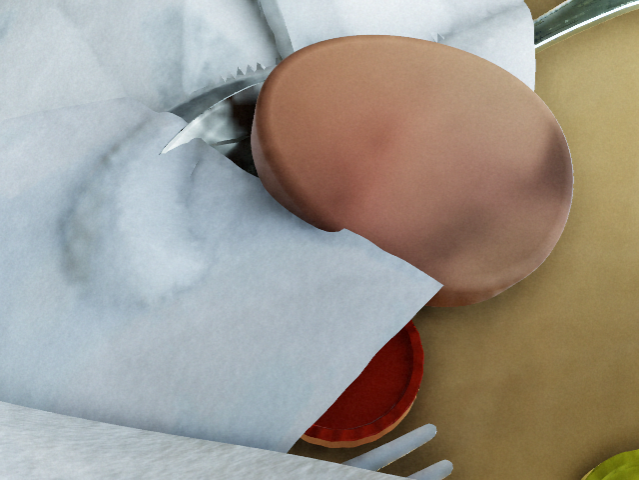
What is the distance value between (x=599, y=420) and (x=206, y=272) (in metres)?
0.082

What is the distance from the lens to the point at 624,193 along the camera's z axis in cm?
17.2

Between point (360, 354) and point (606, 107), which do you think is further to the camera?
point (606, 107)

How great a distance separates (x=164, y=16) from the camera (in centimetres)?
17.4

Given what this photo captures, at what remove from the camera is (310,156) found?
0.454ft

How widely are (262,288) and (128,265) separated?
1.05 inches

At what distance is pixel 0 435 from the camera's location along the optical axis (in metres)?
0.103

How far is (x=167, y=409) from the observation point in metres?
0.126

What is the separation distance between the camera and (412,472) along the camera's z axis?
0.142 meters

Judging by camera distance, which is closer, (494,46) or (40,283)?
(40,283)

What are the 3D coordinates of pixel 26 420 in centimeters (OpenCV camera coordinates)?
(-4.5, 2.7, 11.4)

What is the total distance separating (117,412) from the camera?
0.129m

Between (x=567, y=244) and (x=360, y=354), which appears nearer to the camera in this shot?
(x=360, y=354)

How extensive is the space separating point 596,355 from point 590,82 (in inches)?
2.87

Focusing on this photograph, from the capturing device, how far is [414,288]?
0.122 metres

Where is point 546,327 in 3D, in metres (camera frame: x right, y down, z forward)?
(0.048, 0.018, 0.156)

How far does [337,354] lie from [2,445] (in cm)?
5.1
